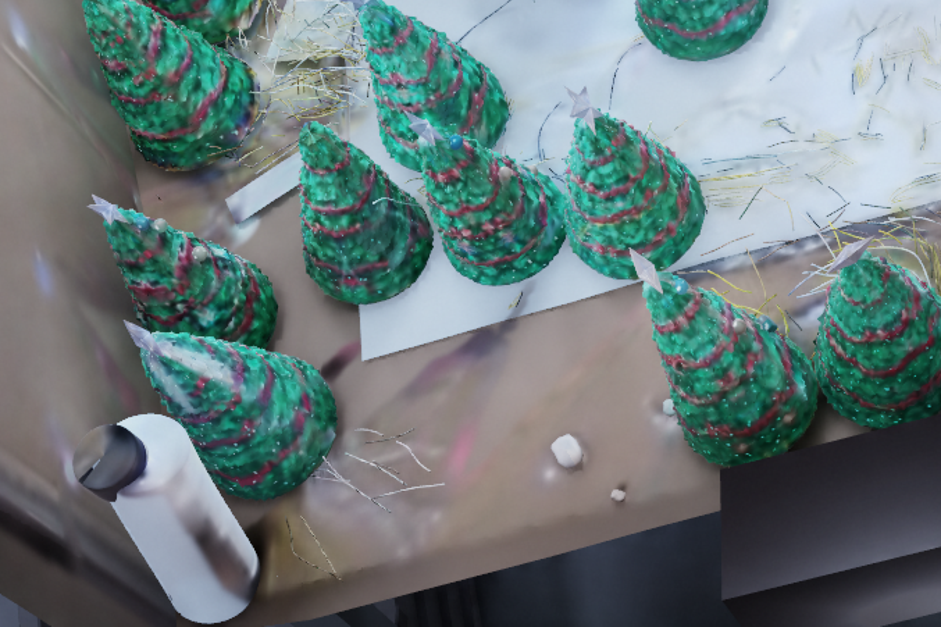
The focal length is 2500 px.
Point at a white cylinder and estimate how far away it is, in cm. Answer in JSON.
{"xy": [175, 497], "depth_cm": 165.7}
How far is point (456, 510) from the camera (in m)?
1.755
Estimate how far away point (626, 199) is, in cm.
173.9
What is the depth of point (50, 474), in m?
1.643
